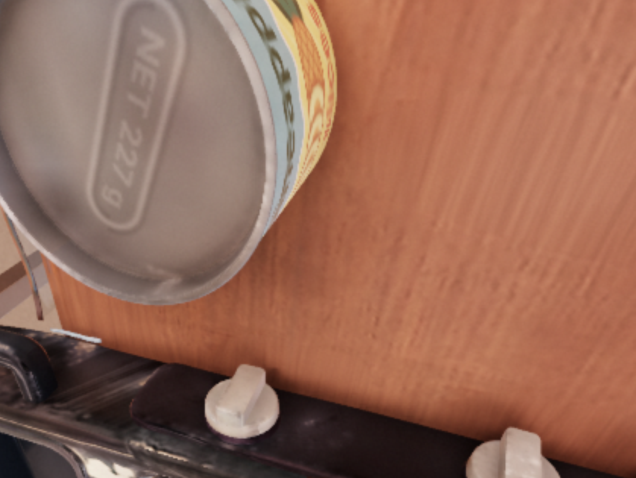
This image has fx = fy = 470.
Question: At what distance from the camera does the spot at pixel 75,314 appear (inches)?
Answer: I'd say 7.3 in.

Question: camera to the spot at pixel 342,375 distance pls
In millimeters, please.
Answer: Approximately 169 mm.

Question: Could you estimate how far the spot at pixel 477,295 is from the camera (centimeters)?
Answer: The camera is 14.8 cm from the spot at pixel 477,295.

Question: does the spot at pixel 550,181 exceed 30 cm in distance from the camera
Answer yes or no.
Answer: no

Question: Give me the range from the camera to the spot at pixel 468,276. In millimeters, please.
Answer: About 146 mm from the camera.

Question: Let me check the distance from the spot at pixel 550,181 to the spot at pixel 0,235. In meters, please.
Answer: My estimate is 1.314 m.

